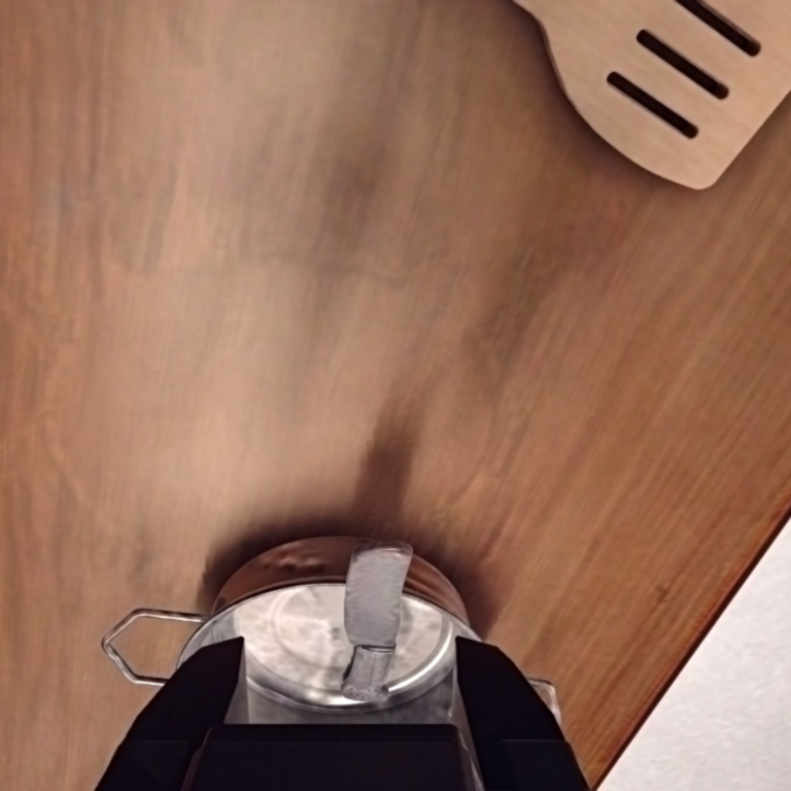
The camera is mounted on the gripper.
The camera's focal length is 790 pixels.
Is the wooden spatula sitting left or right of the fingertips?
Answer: right
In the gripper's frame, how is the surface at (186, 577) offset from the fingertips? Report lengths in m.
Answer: 0.057 meters left, 0.023 meters down and 0.108 meters forward
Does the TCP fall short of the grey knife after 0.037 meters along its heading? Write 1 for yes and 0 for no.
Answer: 1
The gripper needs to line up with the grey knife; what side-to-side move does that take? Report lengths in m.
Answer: 0.003 meters right
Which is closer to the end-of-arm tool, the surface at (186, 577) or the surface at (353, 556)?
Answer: the surface at (353, 556)
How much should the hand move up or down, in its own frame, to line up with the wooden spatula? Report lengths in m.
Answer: 0.126 meters up
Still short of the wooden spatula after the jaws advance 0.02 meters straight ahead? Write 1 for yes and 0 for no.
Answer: 1
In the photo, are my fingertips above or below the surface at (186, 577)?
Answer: below
